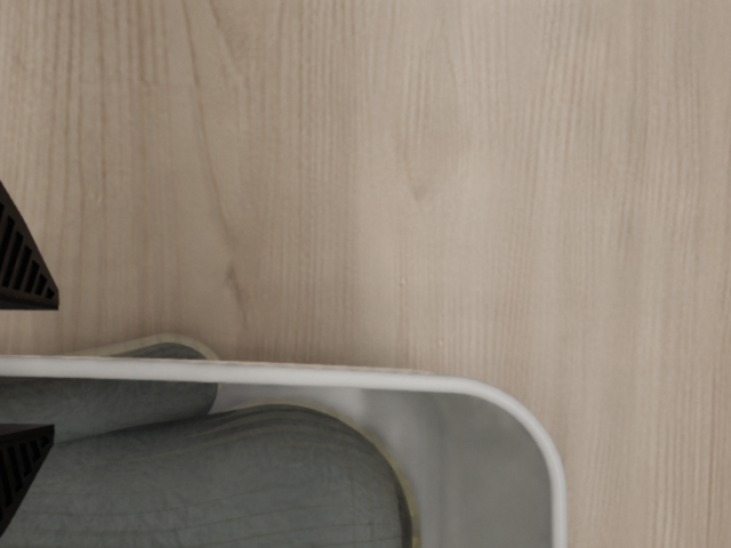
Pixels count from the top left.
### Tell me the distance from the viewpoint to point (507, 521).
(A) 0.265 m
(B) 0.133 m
A

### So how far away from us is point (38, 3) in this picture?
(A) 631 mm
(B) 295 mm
B

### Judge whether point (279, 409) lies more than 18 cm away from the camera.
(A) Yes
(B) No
A

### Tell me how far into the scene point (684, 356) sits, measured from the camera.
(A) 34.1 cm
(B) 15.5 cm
A

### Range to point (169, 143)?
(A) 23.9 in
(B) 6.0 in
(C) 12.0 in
C

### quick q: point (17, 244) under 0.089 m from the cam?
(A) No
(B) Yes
A

